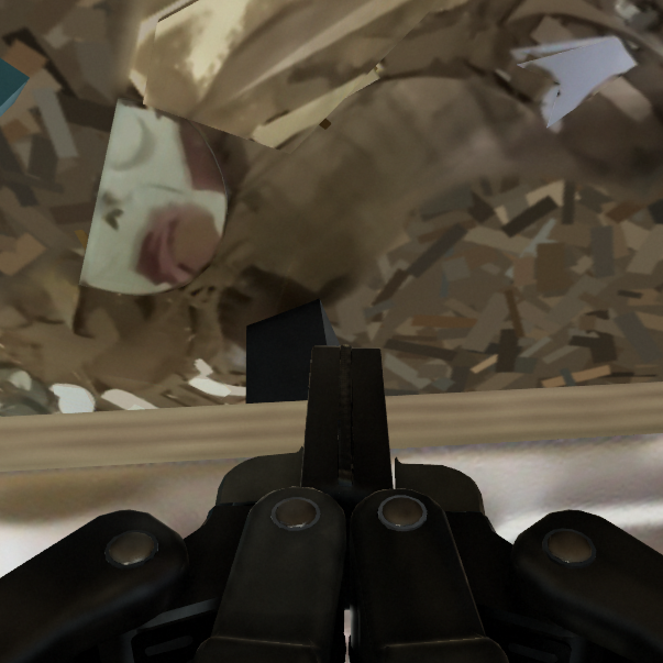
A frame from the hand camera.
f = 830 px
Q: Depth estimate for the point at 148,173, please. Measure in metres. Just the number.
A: 1.003
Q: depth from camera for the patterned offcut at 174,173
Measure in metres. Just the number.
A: 1.005
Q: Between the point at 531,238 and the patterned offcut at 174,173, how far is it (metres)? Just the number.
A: 0.503
